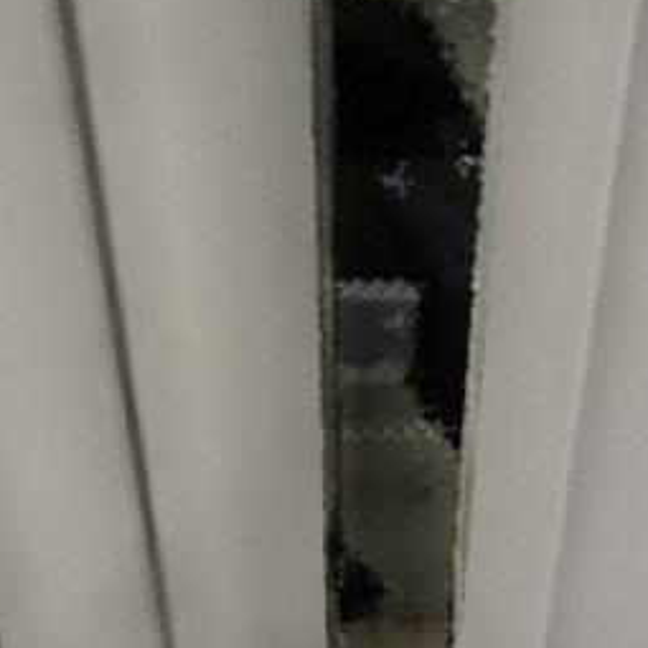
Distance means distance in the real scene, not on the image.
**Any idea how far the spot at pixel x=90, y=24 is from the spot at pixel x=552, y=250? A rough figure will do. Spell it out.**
Five centimetres.

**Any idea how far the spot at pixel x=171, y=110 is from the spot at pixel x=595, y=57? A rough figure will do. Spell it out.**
Four centimetres.

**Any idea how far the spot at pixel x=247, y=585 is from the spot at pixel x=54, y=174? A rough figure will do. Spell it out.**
Six centimetres.

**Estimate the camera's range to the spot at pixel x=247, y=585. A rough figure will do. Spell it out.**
Nine centimetres.

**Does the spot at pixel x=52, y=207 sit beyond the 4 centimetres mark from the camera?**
Yes.

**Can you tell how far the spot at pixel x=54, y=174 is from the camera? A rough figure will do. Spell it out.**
Seven centimetres.

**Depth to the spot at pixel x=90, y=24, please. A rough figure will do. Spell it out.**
Six centimetres.

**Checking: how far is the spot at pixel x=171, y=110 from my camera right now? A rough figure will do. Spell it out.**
Six centimetres.

